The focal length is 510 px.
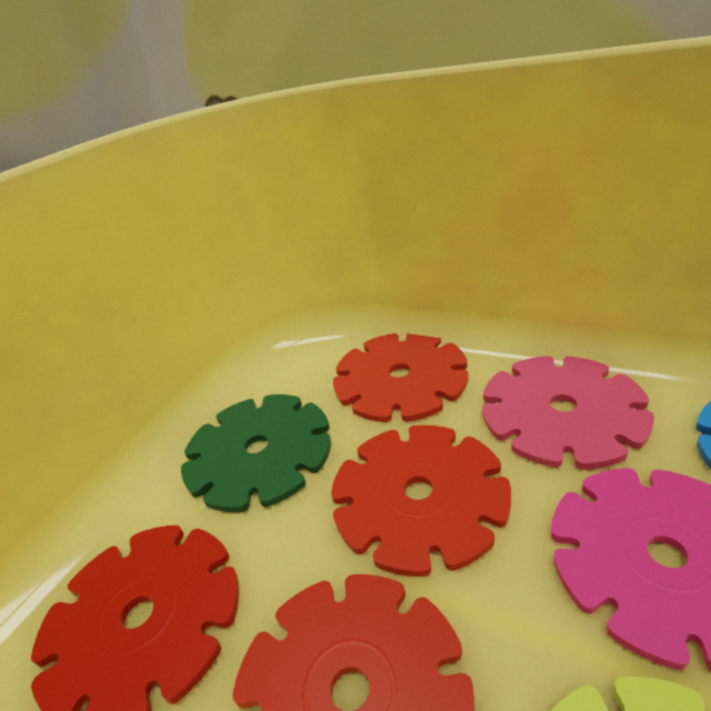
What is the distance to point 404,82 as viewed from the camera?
112mm

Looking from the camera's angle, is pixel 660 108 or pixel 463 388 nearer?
pixel 660 108

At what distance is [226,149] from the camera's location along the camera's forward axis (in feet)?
0.40

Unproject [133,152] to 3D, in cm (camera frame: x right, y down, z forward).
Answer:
(-4.9, -4.4, 11.1)

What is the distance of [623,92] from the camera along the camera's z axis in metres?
0.10

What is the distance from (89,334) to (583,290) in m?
0.11

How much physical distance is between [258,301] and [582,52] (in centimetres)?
9.2

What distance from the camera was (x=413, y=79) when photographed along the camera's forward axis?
0.363 feet

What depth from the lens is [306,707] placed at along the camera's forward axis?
0.07m

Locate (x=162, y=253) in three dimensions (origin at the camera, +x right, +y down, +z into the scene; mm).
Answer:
(-45, -24, 118)

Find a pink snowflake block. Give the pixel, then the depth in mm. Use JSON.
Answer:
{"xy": [619, 402], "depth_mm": 104}

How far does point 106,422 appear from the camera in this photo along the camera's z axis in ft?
0.35

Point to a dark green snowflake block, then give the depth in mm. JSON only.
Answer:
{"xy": [284, 453], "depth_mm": 108}

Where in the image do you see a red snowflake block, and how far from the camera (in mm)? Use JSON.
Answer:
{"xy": [104, 658], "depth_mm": 78}

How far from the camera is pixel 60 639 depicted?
0.269 ft

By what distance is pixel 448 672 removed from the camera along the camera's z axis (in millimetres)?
71

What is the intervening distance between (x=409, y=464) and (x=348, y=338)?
0.171 ft

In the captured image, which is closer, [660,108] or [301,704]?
[301,704]

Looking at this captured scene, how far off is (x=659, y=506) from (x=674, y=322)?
4.4 cm

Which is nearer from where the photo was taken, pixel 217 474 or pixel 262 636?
pixel 262 636
